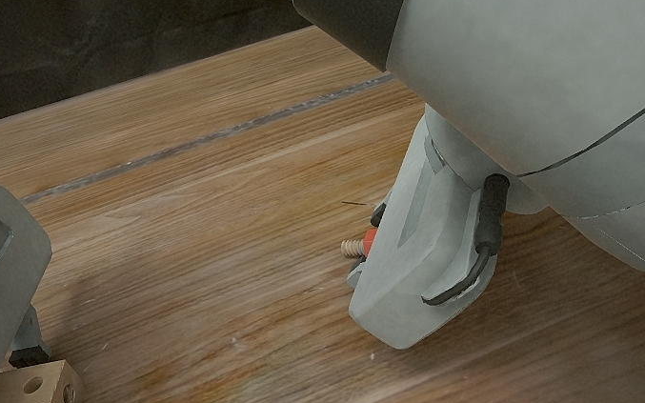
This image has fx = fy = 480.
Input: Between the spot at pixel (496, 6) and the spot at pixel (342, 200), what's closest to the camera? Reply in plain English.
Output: The spot at pixel (496, 6) and the spot at pixel (342, 200) differ in depth, and the closer of them is the spot at pixel (496, 6).
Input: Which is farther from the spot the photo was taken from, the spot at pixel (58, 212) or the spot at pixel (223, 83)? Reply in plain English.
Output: Comparing the spot at pixel (223, 83) and the spot at pixel (58, 212), the more distant object is the spot at pixel (223, 83).
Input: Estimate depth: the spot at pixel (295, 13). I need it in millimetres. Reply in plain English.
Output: Looking through the camera, the spot at pixel (295, 13) is about 796 mm away.
